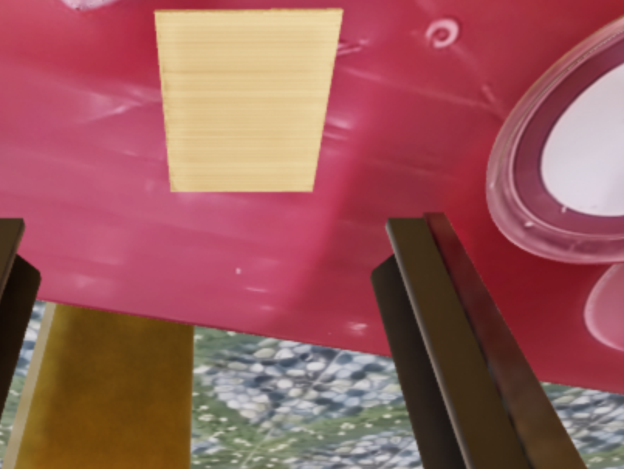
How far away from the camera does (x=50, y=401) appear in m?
0.486

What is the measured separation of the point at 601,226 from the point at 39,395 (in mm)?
458

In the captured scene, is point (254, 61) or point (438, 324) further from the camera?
point (254, 61)

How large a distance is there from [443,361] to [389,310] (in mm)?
26

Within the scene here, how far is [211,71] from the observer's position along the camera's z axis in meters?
0.197

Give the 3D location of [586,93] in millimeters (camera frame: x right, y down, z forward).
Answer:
(104, -57, 231)

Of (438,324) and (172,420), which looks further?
(172,420)

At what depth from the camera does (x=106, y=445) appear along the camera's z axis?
494 millimetres

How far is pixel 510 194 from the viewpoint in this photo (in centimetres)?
26.9

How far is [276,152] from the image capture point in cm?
23.1

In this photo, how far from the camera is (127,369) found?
1.799ft

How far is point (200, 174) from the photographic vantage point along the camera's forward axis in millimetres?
234

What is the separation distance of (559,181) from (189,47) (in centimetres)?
17.6

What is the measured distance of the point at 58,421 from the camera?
1.576 feet

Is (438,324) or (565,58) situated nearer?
(438,324)

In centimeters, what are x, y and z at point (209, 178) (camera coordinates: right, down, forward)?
(-4.6, -2.5, 23.7)

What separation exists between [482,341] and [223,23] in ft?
0.446
